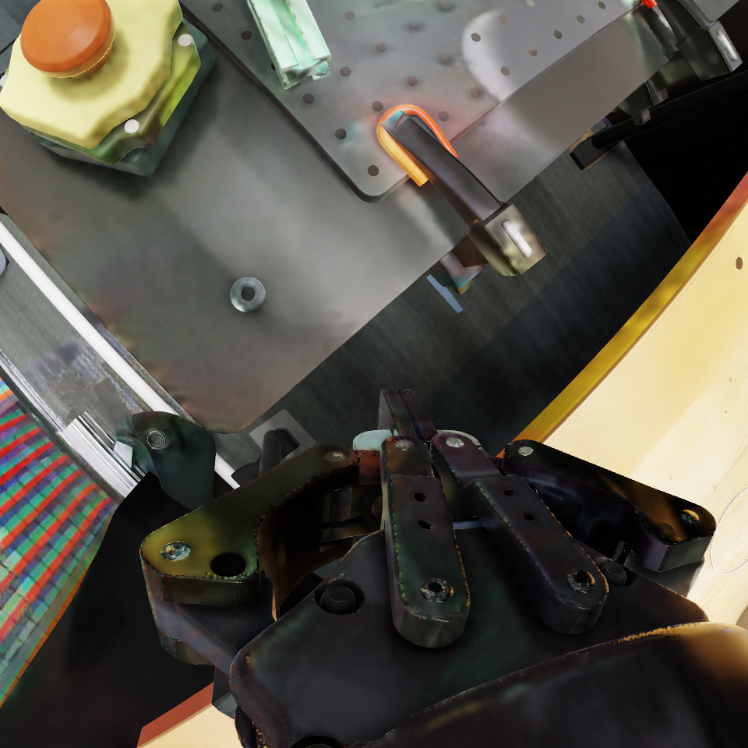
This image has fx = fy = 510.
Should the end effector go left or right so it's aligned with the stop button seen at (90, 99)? left
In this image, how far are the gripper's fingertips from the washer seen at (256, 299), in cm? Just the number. 11.9
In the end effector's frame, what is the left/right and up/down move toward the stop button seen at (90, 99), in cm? 12.1 left, 12.0 up
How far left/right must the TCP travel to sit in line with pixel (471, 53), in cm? 6.4 right
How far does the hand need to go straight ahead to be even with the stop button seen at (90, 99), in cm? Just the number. 6.2
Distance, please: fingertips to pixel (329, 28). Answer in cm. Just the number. 20.7
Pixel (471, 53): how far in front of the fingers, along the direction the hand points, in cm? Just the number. 12.3
